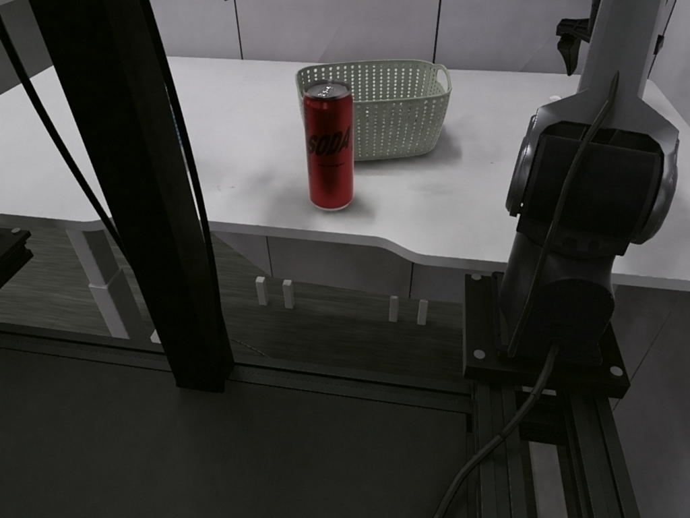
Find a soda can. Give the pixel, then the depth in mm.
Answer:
(334, 120), 538 mm

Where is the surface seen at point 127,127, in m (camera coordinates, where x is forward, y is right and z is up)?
(0.272, -0.119, 0.072)

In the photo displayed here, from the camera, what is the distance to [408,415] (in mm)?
410

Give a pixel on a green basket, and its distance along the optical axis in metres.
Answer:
(385, 141), 0.688 metres

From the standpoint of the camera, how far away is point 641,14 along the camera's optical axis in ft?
1.120

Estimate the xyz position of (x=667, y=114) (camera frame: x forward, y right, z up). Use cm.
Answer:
(82.0, 53.3, 23.9)

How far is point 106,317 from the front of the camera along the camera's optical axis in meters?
1.176

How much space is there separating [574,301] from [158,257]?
11.26 inches

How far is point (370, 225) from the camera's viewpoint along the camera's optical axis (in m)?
0.596

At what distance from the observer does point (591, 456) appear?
1.164ft

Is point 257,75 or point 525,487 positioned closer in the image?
point 257,75

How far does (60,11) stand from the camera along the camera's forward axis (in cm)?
23.7

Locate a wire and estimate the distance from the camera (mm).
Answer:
(447, 496), 341 mm

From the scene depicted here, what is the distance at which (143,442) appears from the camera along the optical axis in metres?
0.395

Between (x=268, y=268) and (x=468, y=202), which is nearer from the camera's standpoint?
(x=468, y=202)

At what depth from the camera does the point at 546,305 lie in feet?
1.152

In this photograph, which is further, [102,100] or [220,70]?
[220,70]

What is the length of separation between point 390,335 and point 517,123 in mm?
788

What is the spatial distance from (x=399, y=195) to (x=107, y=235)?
1514mm

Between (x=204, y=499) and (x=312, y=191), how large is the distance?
0.363 metres
